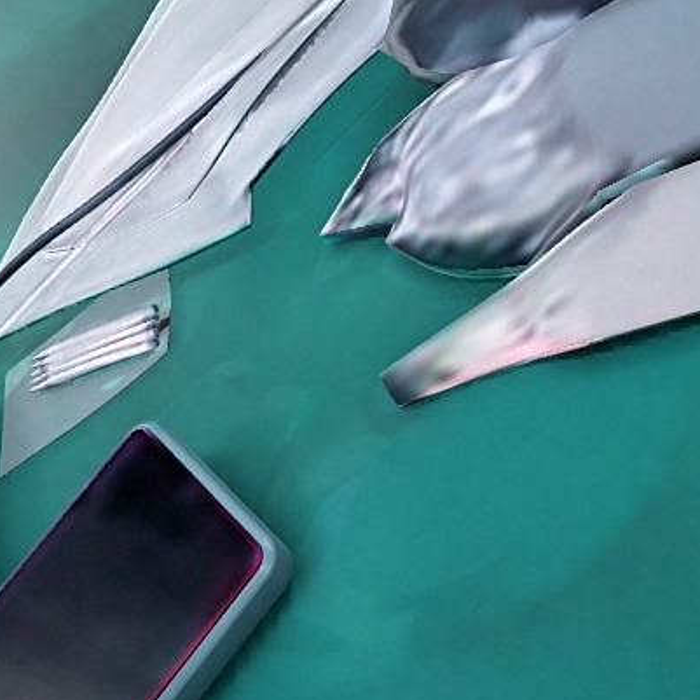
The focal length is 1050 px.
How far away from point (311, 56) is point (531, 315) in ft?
0.649

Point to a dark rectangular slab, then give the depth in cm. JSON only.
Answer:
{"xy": [168, 542], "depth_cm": 28.0}

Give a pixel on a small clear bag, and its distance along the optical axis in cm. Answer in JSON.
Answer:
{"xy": [34, 404], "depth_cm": 42.2}

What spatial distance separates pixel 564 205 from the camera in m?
0.267

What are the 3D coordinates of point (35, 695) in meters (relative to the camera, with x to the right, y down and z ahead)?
(-0.078, 0.086, 0.279)

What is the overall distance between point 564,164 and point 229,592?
0.135 meters

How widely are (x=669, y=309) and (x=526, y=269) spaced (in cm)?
5.3

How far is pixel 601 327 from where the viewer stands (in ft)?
0.771

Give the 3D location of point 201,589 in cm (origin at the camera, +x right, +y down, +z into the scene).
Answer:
(-3.6, 5.8, 26.6)

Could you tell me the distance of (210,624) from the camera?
0.260 m

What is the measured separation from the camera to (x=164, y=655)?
26.3 cm

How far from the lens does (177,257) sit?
1.304 feet

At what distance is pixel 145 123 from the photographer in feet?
1.509

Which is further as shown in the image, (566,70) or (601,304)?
(566,70)

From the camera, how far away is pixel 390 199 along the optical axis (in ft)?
1.061

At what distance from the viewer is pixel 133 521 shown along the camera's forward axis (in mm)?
291

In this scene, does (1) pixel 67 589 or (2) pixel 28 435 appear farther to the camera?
(2) pixel 28 435

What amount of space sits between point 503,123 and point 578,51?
0.091 feet
